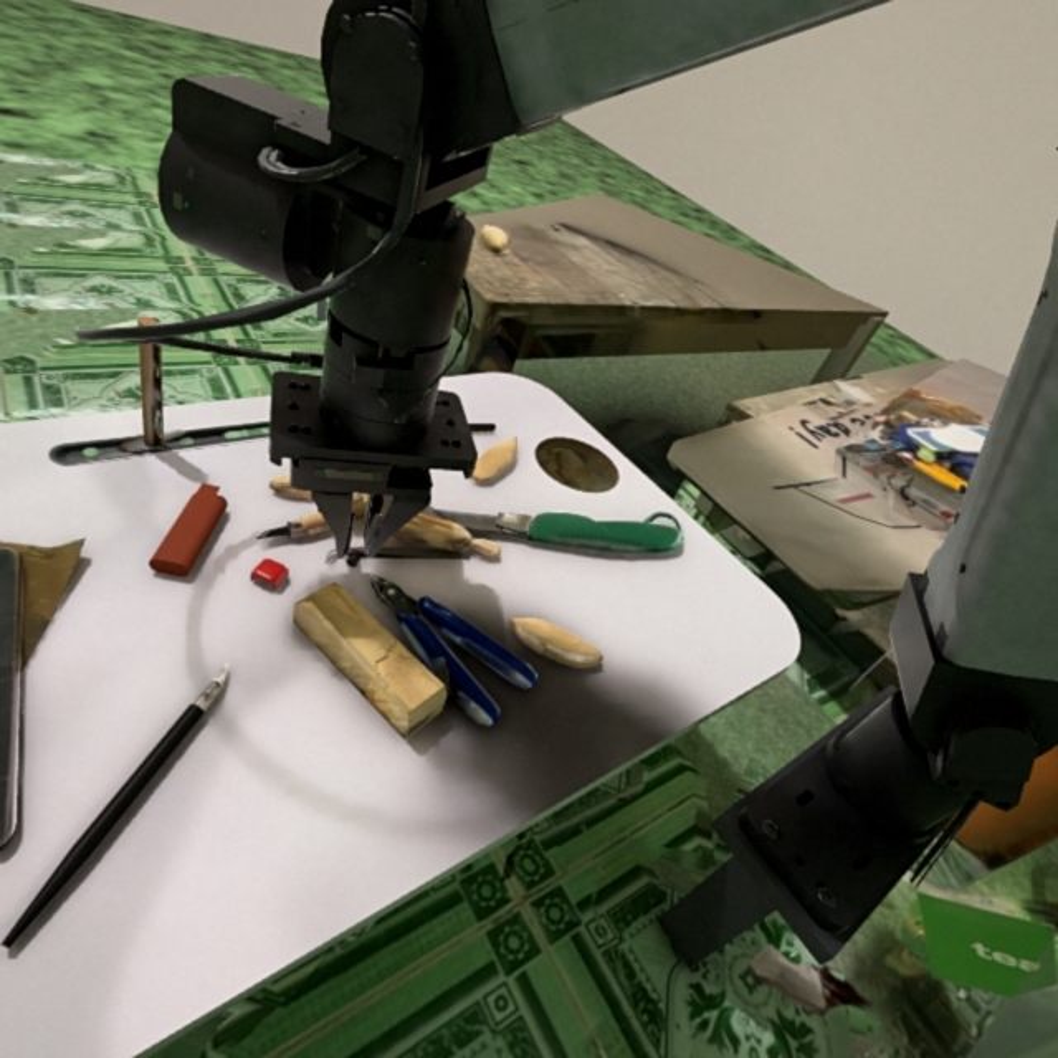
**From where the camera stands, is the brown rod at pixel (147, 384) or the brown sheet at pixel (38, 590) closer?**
Pretty sure it's the brown sheet.

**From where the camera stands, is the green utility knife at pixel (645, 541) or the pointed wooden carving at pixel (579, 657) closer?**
Pretty sure it's the pointed wooden carving.

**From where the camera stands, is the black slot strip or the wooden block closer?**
Pretty sure it's the wooden block.

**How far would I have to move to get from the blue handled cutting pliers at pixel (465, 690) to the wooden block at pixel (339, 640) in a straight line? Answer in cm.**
Roughly 7.4 cm in a straight line.

